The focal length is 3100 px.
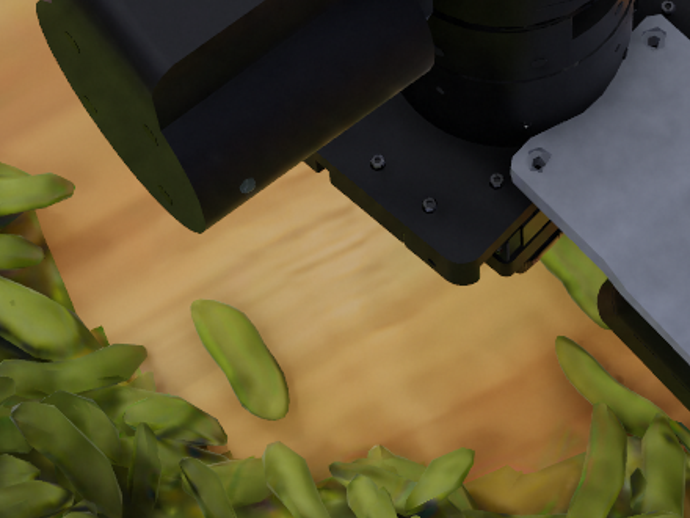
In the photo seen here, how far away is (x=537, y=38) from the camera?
657mm

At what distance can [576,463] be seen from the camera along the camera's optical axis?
2.607 feet

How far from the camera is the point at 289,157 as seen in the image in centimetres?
61.5

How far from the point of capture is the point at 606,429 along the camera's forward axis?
2.593 feet

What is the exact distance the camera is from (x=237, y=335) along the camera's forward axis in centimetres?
81.5

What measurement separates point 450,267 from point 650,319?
0.047 metres

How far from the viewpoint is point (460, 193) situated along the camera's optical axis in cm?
70.0

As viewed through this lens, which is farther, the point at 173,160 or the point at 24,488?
the point at 24,488

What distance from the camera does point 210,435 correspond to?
81.0cm

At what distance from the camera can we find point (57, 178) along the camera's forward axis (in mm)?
827

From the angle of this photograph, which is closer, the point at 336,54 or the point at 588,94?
the point at 336,54

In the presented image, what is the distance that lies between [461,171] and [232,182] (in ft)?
0.348

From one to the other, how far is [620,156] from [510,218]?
0.028 m

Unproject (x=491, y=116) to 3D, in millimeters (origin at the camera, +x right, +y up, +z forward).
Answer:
(33, 32, 690)

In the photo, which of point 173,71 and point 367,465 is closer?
point 173,71

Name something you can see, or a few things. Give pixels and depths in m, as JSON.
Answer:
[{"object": "short loose pod", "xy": [253, 366], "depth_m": 0.811}]

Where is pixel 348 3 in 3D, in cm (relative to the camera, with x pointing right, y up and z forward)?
(0.1, 5.0, 60.3)

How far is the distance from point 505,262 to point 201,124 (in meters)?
0.134
